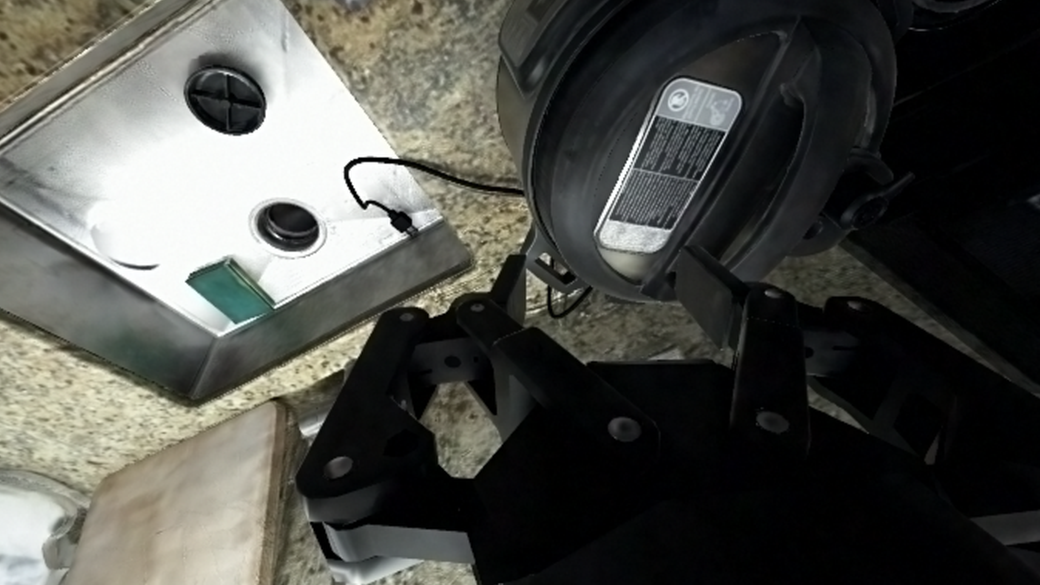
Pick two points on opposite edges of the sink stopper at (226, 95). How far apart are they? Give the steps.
True span ≈ 8.3 cm
Opposite edges: (211, 128), (240, 69)
Span in the image = √((240 − 211)² + (128 − 69)²) = 66 px
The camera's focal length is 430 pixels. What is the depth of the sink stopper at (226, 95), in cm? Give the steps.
Depth = focal length × true span / span in the image = 430 × 8.3 / 66 = 54.1 cm
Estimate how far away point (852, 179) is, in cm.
25.5
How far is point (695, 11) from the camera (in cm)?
20.5
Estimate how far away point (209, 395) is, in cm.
66.3
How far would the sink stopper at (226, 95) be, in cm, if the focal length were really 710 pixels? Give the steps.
Depth = focal length × true span / span in the image = 710 × 8.3 / 66 = 89.3 cm
